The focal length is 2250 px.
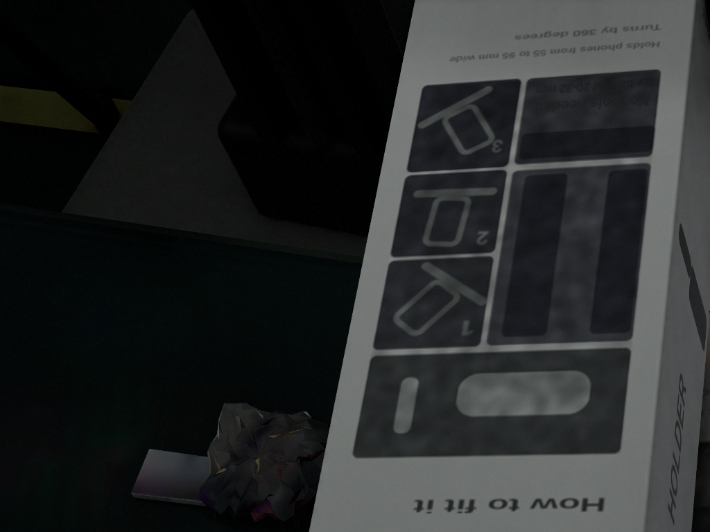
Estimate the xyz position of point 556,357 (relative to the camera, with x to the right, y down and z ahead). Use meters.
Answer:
(0.039, 0.018, 0.431)

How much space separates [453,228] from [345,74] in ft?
2.603

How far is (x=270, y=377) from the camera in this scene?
681 mm

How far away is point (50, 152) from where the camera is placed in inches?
71.52

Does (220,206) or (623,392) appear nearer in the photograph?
(623,392)

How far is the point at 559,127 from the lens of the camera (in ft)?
1.533

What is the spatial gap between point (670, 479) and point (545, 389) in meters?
0.029

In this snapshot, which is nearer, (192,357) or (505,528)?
(505,528)

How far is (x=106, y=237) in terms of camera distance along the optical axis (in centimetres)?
73.8

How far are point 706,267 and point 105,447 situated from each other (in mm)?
262

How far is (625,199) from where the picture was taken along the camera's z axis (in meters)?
0.450

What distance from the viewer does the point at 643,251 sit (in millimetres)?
441

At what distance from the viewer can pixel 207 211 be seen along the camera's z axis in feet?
4.699

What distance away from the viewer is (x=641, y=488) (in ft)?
1.336

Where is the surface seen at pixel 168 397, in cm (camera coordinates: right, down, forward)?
(-5.7, 4.0, 68.8)

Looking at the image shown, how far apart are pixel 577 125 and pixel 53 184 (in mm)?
1357

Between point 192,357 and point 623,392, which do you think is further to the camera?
point 192,357

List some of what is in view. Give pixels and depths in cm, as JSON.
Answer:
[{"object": "crumpled scrap", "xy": [283, 476], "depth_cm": 64.3}]
